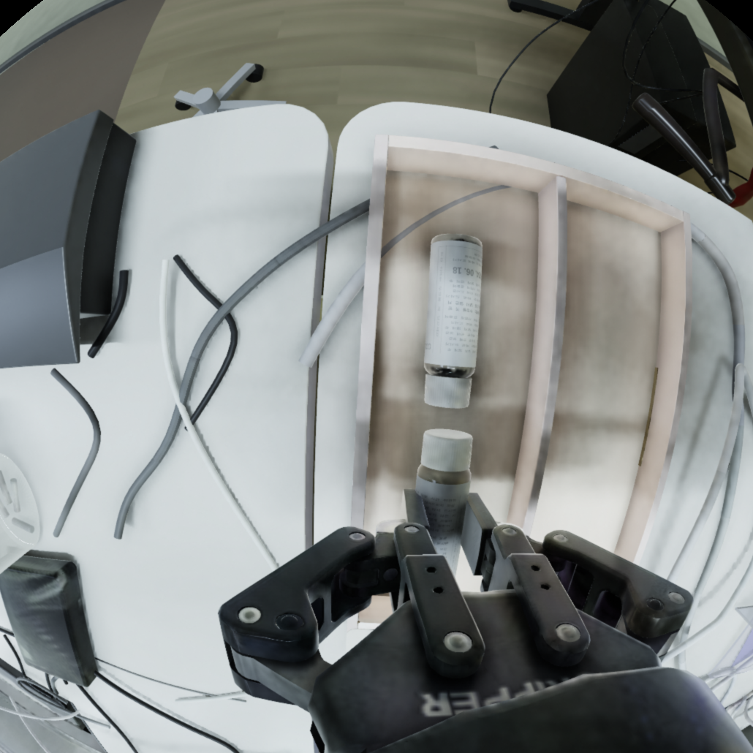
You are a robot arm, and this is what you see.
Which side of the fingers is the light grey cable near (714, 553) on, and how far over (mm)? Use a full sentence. The sideways correction needed to align the end effector with the light grey cable near (714, 553) is 247 millimeters to the right.
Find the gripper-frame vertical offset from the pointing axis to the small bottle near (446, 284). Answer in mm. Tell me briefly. Move 101 millimeters up.
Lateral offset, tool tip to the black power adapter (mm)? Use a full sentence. Laterally, the black power adapter lies away from the gripper tips by 304 millimeters to the left.
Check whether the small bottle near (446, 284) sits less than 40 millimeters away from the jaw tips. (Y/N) N
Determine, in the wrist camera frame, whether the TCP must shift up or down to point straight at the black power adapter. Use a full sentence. Seen from the hand camera, aiming at the black power adapter calls for a shift down.
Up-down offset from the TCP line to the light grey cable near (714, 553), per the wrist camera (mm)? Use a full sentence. In the gripper's frame, the light grey cable near (714, 553) sits relative to its pointing line, up or down, at 69 millimeters down.
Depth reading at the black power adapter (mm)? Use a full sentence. The camera is separated from the black power adapter by 213 millimeters.
